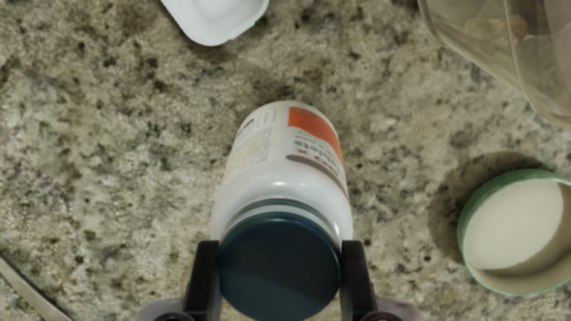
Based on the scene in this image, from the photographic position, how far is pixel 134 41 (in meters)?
0.268

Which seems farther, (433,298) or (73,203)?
(433,298)

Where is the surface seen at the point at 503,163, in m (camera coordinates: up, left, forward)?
(-0.002, -0.117, 0.294)

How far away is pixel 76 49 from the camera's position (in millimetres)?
269

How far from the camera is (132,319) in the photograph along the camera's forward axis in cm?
33.2

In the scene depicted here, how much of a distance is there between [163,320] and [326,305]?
0.059 metres

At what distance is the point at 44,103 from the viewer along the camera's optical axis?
28.0cm

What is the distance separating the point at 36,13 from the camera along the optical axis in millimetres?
263

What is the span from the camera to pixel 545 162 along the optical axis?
0.964ft

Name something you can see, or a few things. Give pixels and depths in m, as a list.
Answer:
- green jar lid (507, 250): 0.313 m
- silver spoon (47, 306): 0.319 m

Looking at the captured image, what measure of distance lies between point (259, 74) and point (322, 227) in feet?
0.421

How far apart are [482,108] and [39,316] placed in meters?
0.283

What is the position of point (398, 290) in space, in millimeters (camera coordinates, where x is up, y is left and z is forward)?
(-78, -67, 325)

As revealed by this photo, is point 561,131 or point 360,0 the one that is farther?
point 561,131

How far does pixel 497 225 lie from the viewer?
12.06 inches

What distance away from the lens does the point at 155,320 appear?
0.432 feet

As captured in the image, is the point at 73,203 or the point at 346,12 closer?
the point at 346,12
